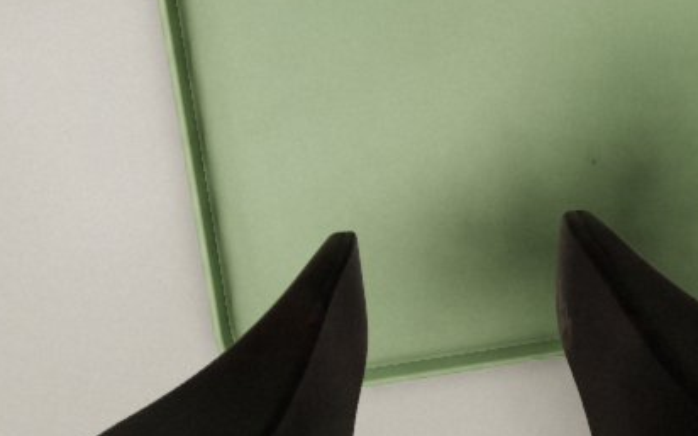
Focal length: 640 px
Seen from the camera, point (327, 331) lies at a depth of 0.094 m.
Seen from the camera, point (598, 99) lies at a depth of 0.279 m.
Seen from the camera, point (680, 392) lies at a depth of 0.063 m.
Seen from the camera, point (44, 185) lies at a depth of 0.286 m.
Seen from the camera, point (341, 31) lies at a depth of 0.273 m.
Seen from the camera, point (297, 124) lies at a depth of 0.280 m.
